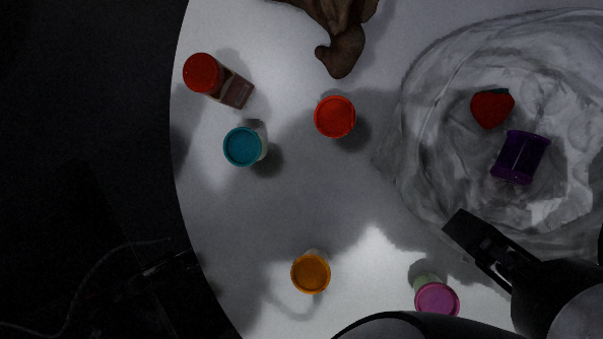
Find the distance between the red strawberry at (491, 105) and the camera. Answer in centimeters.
Looking through the camera, the red strawberry at (491, 105) is about 35.4 centimetres away.
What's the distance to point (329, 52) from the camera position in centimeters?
From the lens, point (329, 52) is about 38.9 centimetres away.
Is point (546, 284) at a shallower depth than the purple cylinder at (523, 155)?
Yes.
